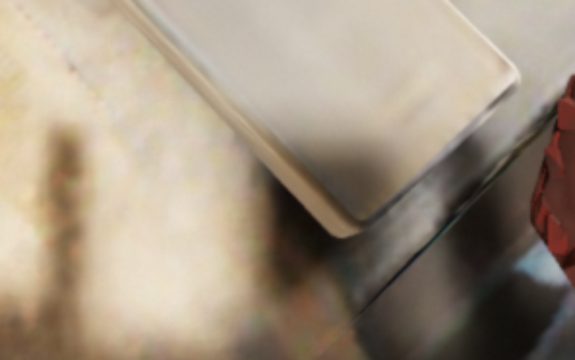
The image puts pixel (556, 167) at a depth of 0.071 m.
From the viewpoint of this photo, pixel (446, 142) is 0.112 m away.
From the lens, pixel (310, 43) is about 0.112 m away.
